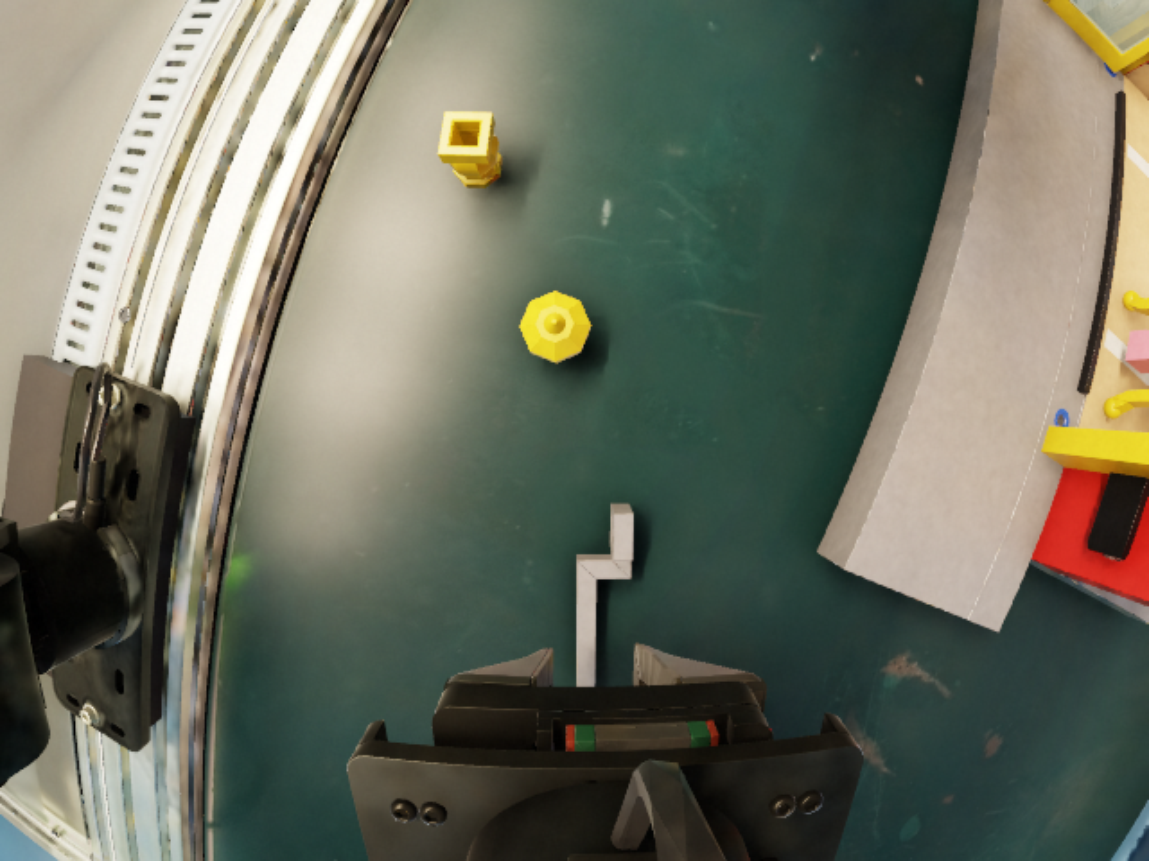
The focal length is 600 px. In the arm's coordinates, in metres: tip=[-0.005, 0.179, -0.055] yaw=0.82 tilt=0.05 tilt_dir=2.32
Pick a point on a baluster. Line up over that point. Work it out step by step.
Baluster: at (469, 160)
Where the gripper would land: (590, 627)
Offset right in the image ≈ -0.047 m
Offset up in the image ≈ 0.187 m
Image right, in the arm's axes = (cos(yaw), sin(yaw)) = (cos(0.82), sin(0.82)) = (0.682, 0.731)
Image up, in the arm's axes = (-sin(yaw), cos(yaw)) = (-0.731, 0.682)
Move = offset right × image right + offset up × image up = -0.047 × (0.682, 0.731) + 0.187 × (-0.731, 0.682) = (-0.169, 0.093) m
Target = tip + move = (-0.005, 0.179) + (-0.169, 0.093) = (-0.174, 0.272) m
Distance to move = √((-0.169)² + 0.093²) = 0.193 m
Already lined up (within 0.02 m)? 0.193 ≥ 0.02, so no
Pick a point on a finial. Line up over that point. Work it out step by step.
Finial: at (566, 318)
Where the gripper would land: (590, 627)
Offset right in the image ≈ -0.009 m
Offset up in the image ≈ 0.124 m
Image right, in the arm's axes = (cos(yaw), sin(yaw)) = (cos(0.82), sin(0.82)) = (0.682, 0.731)
Image up, in the arm's axes = (-sin(yaw), cos(yaw)) = (-0.731, 0.682)
Move = offset right × image right + offset up × image up = -0.009 × (0.682, 0.731) + 0.124 × (-0.731, 0.682) = (-0.097, 0.078) m
Target = tip + move = (-0.005, 0.179) + (-0.097, 0.078) = (-0.102, 0.257) m
Distance to move = √((-0.097)² + 0.078²) = 0.124 m
Already lined up (within 0.02 m)? 0.124 ≥ 0.02, so no
